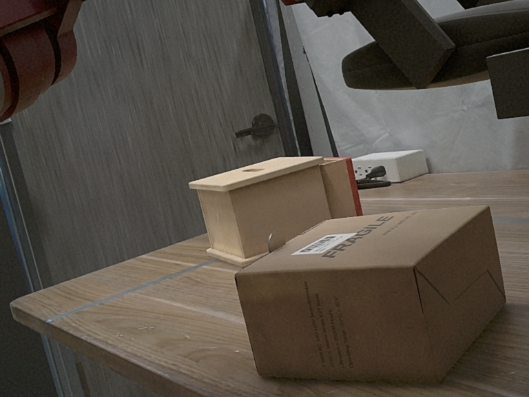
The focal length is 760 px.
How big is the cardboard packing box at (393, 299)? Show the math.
Physical size ≈ 21.2 cm
Edges: (243, 314), (504, 289)
Size in the image = √((504 − 243)² + (314 − 289)²) = 262 px
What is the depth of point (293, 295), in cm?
55.4
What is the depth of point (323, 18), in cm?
148.6
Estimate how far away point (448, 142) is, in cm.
132.2
